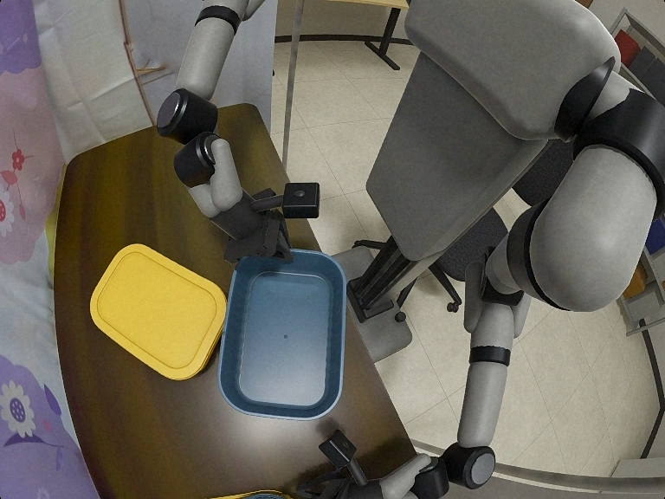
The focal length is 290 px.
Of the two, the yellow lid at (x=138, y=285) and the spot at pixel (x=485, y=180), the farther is the yellow lid at (x=138, y=285).
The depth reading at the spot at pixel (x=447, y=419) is 111.3 cm.
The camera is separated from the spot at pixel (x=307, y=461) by 38.6 cm.
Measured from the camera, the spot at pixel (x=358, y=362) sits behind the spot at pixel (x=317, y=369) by 7.3 cm.
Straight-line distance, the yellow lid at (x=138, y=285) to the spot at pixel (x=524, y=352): 179.9 cm.
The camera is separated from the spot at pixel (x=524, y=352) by 133.0 cm.
